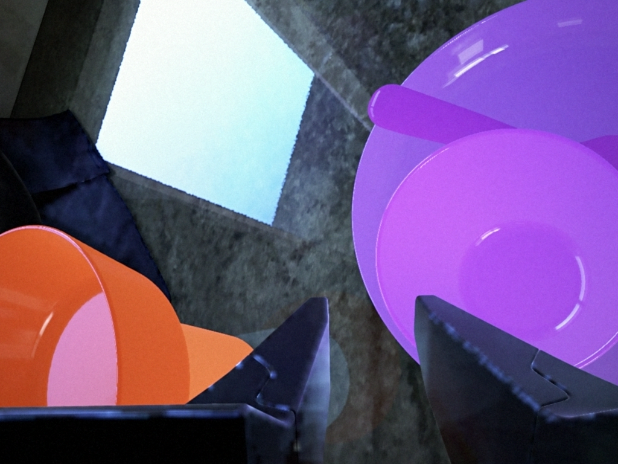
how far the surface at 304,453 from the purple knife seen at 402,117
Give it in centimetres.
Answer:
I get 19.2 centimetres.
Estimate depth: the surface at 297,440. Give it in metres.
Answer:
Estimated at 0.061 metres.
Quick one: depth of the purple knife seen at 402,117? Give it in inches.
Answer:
I'd say 9.2 inches.
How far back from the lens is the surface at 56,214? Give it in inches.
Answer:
I'd say 15.2 inches.
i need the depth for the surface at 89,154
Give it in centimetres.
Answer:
Around 38.1 centimetres.
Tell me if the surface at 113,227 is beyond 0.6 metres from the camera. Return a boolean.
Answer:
false
